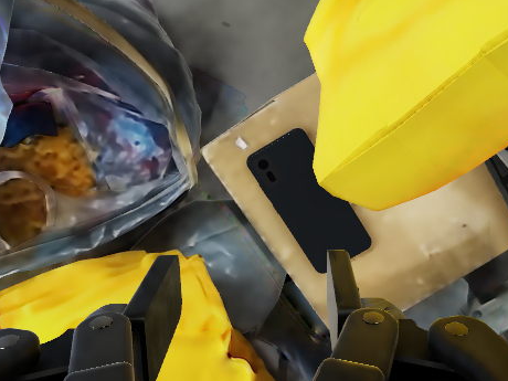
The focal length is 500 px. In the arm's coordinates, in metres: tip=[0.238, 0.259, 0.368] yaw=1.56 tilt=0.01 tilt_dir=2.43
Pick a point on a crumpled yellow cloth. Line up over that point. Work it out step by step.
Crumpled yellow cloth: pixel (410, 33)
Where the gripper would land: (279, 106)
Offset right in the image ≈ 0.058 m
Offset up in the image ≈ 0.079 m
Image right, in the arm's axes = (cos(yaw), sin(yaw)) = (cos(1.56), sin(1.56)) = (0.011, 1.000)
Image up, in the arm's axes = (-sin(yaw), cos(yaw)) = (-1.000, 0.011)
Move = offset right × image right + offset up × image up = 0.058 × (0.011, 1.000) + 0.079 × (-1.000, 0.011) = (-0.078, 0.059) m
Target = tip + move = (0.238, 0.259) + (-0.078, 0.059) = (0.160, 0.318) m
Distance to move = √((-0.078)² + 0.059²) = 0.098 m
Lined up before moving (within 0.02 m)? 0.098 ≥ 0.02, so no
